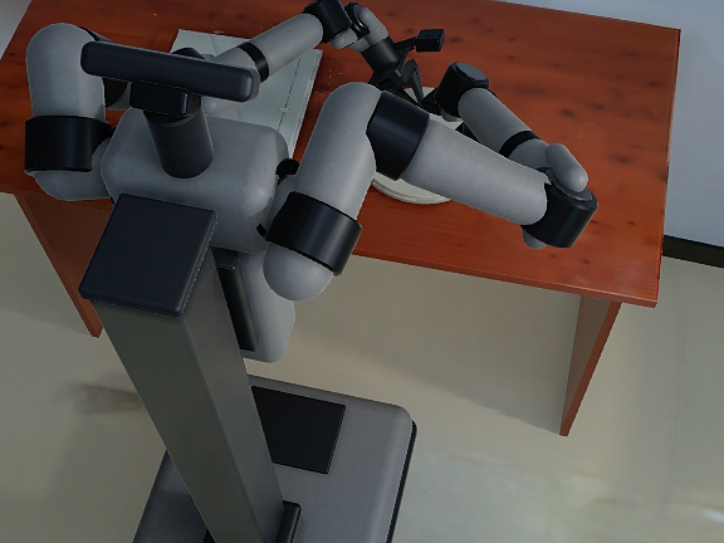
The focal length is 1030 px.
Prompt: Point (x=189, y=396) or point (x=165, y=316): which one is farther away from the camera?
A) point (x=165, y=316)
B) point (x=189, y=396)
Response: B) point (x=189, y=396)

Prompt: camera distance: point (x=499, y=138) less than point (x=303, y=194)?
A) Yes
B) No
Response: B) No

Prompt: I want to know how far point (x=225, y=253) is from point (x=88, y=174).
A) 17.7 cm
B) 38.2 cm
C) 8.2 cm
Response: A) 17.7 cm

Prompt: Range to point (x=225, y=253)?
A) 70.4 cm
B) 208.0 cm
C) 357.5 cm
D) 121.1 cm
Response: D) 121.1 cm

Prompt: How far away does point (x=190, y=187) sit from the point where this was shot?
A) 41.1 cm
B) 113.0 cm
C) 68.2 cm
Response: B) 113.0 cm

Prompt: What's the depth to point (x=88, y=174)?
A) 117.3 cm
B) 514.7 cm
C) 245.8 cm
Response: A) 117.3 cm

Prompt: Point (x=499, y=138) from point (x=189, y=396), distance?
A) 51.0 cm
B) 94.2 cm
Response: A) 51.0 cm

